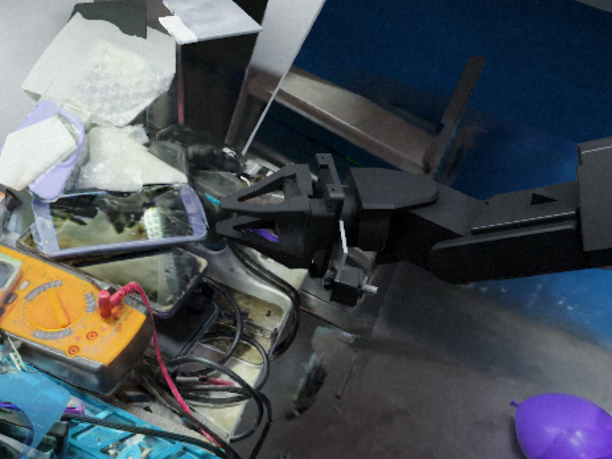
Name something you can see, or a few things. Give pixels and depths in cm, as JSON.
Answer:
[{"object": "off-white sheet", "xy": [98, 167], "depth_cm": 104.8}, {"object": "orange multimeter", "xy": [31, 283], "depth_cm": 96.6}, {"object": "phone", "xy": [105, 228], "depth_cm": 101.4}]

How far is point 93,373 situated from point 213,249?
0.861 ft

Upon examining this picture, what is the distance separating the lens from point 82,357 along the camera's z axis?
909 millimetres

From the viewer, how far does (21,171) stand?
3.308 feet

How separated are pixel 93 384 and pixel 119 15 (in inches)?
19.52

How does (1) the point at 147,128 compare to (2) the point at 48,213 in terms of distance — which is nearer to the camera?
(2) the point at 48,213

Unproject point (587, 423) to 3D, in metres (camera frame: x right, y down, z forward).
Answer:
(0.473, 0.327, 1.955)

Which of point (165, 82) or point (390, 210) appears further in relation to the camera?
point (165, 82)

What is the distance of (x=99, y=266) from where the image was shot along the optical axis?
39.05 inches

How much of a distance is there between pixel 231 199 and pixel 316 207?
77 mm

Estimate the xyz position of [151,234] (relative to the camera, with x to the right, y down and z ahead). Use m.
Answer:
(-0.136, 0.005, 1.019)

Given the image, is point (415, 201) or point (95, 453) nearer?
point (95, 453)

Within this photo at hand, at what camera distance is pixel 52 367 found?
0.924 meters

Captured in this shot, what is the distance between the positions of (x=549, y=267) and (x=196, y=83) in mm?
483

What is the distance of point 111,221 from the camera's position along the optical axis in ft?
3.353

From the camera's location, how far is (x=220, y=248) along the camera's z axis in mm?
1138

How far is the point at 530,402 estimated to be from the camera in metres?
2.025

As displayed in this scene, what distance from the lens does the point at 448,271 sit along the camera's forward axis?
3.455ft
